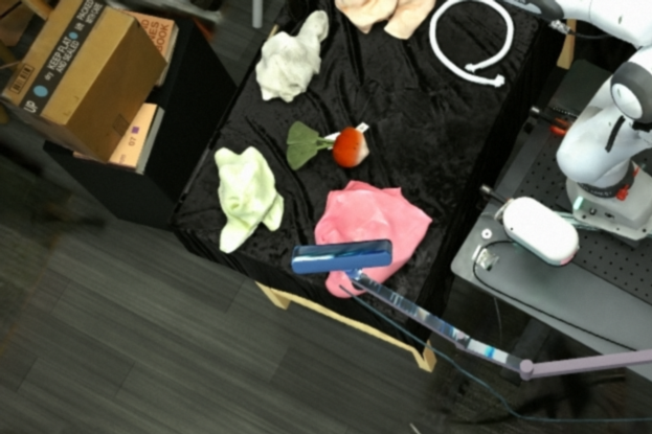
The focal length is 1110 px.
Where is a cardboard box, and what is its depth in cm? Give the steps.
Position in the image: (98, 44)
Edges: (32, 42), (140, 108)
Apparent size = √((140 − 32)² + (108 − 42)²) = 127 px
Real size ≈ 32.2 cm
Depth = focal length × real size ÷ apparent size = 1110 × 32.2 ÷ 127 = 281.4 cm
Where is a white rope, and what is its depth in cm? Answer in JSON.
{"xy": [492, 82], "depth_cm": 255.2}
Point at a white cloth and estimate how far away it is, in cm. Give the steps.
Position in the image: (273, 72)
Edges: (261, 48), (321, 61)
Apparent size = √((321 − 261)² + (61 − 48)²) = 61 px
Real size ≈ 14.3 cm
Depth = focal length × real size ÷ apparent size = 1110 × 14.3 ÷ 61 = 260.2 cm
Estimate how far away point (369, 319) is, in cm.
254.9
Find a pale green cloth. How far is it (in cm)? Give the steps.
Position in the image: (255, 200)
Edges: (247, 148), (252, 233)
Apparent size = √((252 − 247)² + (233 − 148)²) = 85 px
Real size ≈ 19.2 cm
Depth = focal length × real size ÷ apparent size = 1110 × 19.2 ÷ 85 = 250.7 cm
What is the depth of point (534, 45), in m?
2.582
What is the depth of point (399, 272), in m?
2.450
